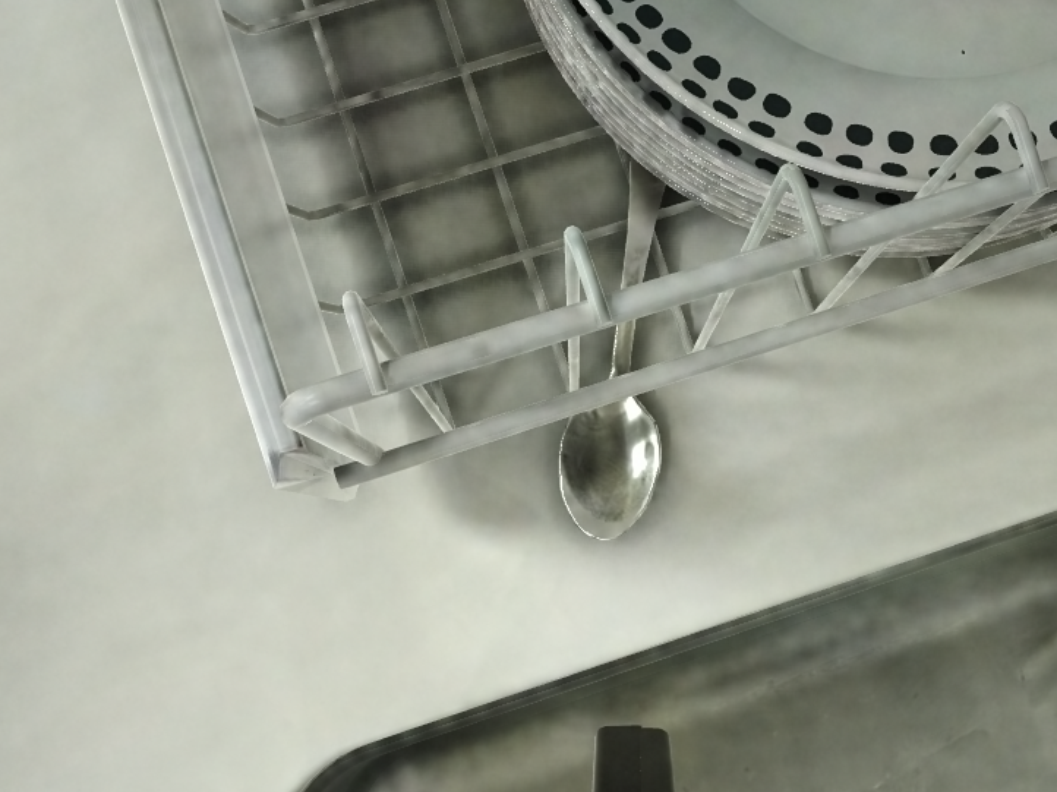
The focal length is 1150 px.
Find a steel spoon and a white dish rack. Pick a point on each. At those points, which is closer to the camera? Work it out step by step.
Steel spoon: pixel (612, 485), depth ≈ 40.9 cm
White dish rack: pixel (157, 27), depth ≈ 27.4 cm
Comparison: 27.4 < 40.9
Answer: white dish rack
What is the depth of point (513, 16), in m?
0.41
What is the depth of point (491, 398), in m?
0.41
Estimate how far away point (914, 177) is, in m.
0.32
